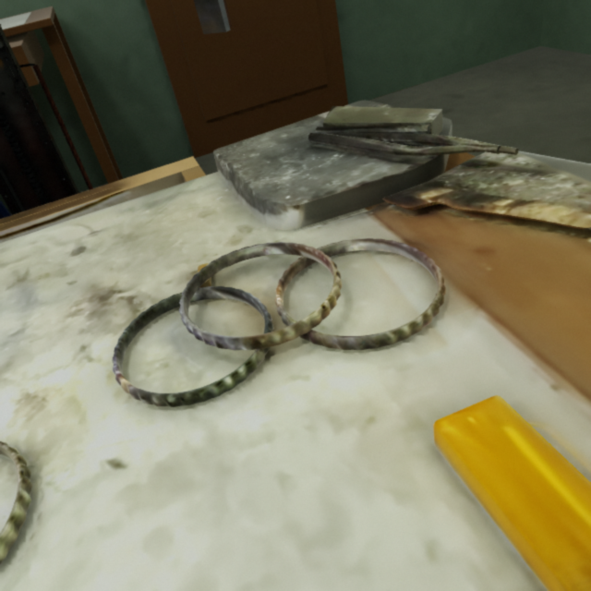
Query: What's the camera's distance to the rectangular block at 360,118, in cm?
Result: Somewhere near 30.3 centimetres.
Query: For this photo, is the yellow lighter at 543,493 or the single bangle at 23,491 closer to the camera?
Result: Should be the yellow lighter.
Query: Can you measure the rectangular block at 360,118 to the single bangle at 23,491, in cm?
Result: Estimated: 24.8 centimetres.
